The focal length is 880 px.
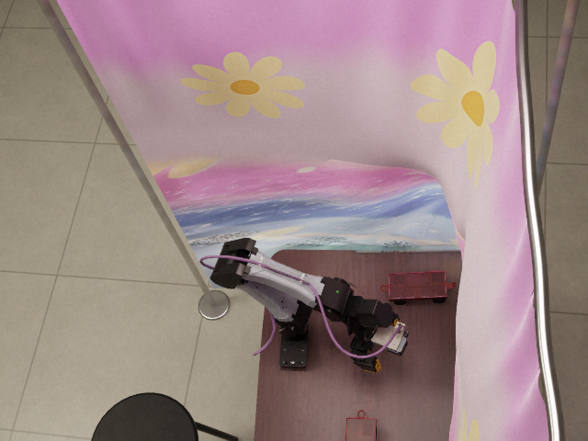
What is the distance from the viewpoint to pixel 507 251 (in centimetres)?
145.8

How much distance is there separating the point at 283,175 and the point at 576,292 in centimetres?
137.2

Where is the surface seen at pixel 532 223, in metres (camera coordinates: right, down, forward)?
(0.315, 0.004, 1.166)

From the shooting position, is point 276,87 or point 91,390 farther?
point 91,390

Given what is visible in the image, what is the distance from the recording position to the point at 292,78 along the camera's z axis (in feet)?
5.864

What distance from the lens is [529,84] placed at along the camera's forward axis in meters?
1.273

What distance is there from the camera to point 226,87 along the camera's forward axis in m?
1.838

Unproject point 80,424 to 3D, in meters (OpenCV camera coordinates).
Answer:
(-0.744, 0.709, 3.072)

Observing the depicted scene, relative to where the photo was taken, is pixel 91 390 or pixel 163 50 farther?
pixel 91 390

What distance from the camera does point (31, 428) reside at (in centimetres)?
308.9

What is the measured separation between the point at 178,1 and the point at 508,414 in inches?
35.62

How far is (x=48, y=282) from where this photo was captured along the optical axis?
3.358 m

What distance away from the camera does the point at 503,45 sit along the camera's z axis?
151.9 centimetres

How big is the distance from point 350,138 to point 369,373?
2.110 feet

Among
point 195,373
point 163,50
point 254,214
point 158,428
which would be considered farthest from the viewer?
point 195,373

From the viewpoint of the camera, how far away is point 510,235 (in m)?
1.448

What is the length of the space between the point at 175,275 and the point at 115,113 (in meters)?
0.826
